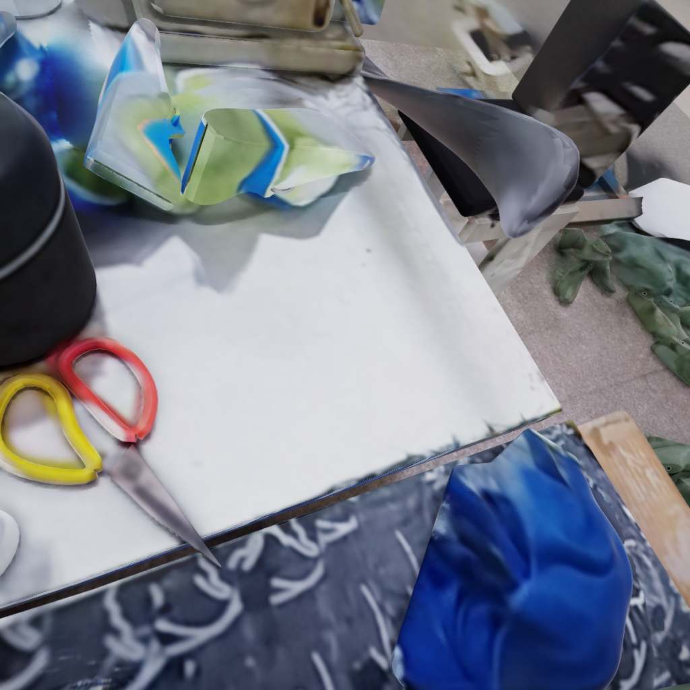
(1) Check: the spot at pixel x=398, y=678 nearer than 0.1 m to camera? True or false?
Solution: False.
(2) I need the actual distance from the blue cloth near x=529, y=567 to the spot at pixel x=398, y=678, not the on-screen one. Report lengths in m.
Solution: 0.116
(3) How far is the spot at pixel x=513, y=678 located from the spot at pixel x=261, y=526? Report lengths in m.
Solution: 0.825
(4) Q: distance between the spot at pixel x=676, y=584 and the spot at pixel x=681, y=457? Report lengths in m.
Solution: 1.231
(5) Compare the depth of the blue cloth near x=529, y=567 and the spot at pixel x=261, y=526; which is closer to the camera?
Solution: blue cloth near x=529, y=567
(6) Estimate the camera's range to the spot at pixel x=676, y=584. Report lengths in m.
Solution: 0.401
(7) i need the depth for the spot at pixel x=681, y=457
Report lengths in m.
Solution: 1.365
